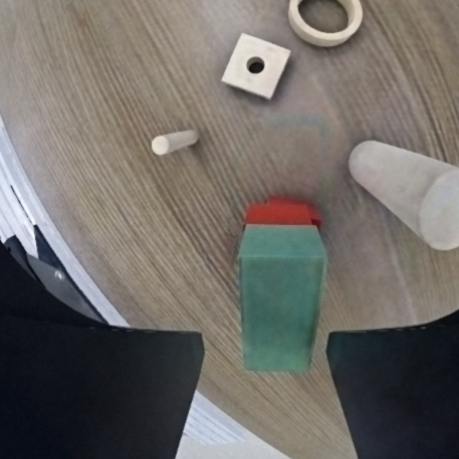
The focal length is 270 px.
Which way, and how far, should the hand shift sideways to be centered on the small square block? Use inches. 0.5 left
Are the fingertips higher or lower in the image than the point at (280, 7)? lower
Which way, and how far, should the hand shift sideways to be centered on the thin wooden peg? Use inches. 1.9 left
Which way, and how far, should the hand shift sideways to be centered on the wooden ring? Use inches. 2.0 right
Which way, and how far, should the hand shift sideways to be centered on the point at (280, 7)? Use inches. 0.4 right
